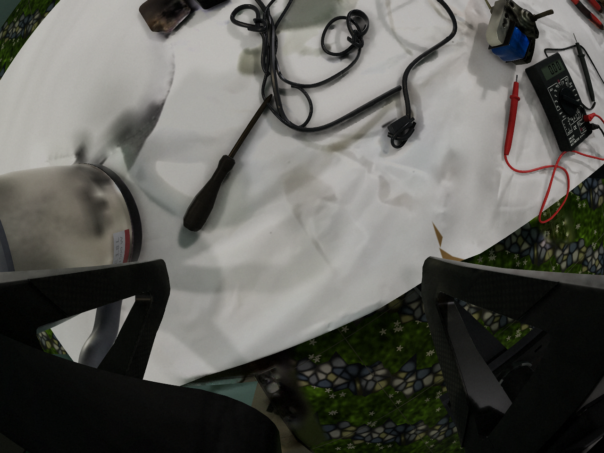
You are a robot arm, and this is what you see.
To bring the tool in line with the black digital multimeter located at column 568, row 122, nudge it right.
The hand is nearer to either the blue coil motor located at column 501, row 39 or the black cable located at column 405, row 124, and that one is the black cable.
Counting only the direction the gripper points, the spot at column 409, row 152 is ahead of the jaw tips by 0.209 m.
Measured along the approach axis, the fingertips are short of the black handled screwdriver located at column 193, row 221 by 0.179 m.
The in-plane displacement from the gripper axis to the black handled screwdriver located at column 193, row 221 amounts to 0.108 m to the left and 0.043 m down.
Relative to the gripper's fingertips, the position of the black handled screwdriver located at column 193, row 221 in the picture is higher.
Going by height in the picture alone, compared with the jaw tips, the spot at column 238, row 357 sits lower.
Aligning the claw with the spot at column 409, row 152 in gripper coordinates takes 0.117 m to the right and 0.023 m up.
